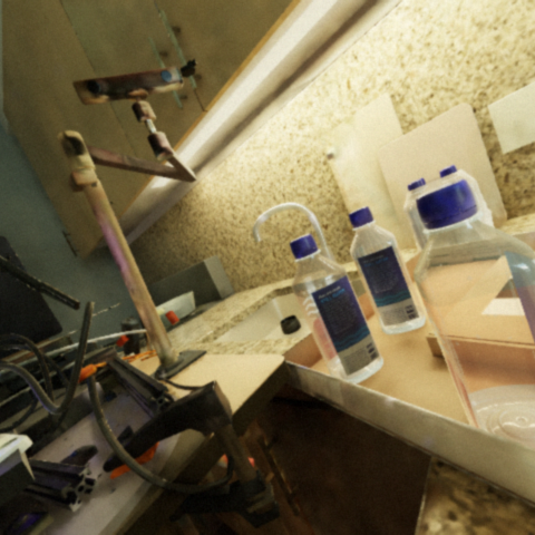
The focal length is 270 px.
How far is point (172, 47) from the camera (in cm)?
71.5
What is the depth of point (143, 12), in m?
0.732
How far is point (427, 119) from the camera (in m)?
0.684
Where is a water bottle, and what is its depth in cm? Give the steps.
Position in the image: (383, 295)
Edges: (364, 225), (407, 330)
Span in pixels = sqrt((407 - 364)^2 + (330 - 225)^2) = 113 px
Actual span ≈ 15.4 cm
Distance = focal length * actual span / span in pixels = 270 * 15.4 / 113 = 36.8 cm
